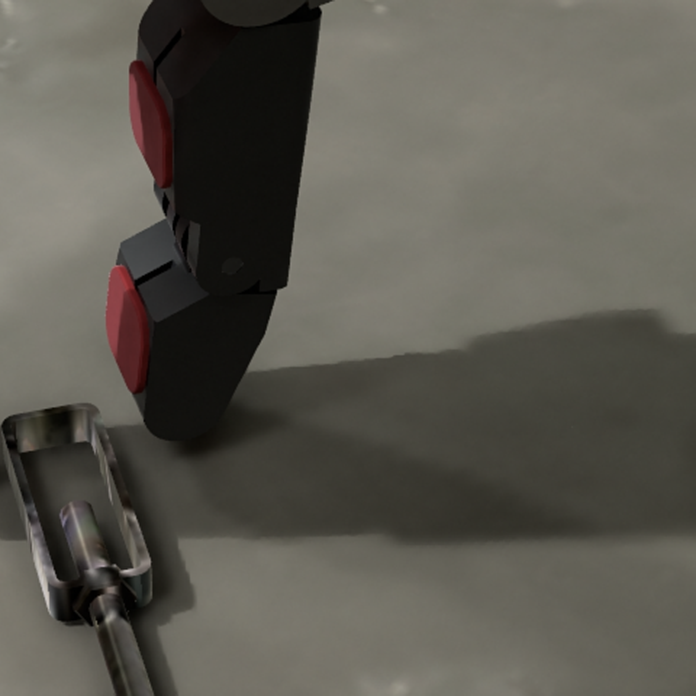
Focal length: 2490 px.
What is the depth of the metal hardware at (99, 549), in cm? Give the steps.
Physical size ≈ 3.1 cm
Edge pixels: (36, 569), (143, 537)
Apparent size = √((143 - 36)² + (569 - 537)²) = 112 px
Distance = focal length × physical size / apparent size = 2490 × 3.1 / 112 = 68.9 cm
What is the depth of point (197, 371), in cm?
71.2
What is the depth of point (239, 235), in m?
0.682
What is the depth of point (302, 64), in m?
0.651
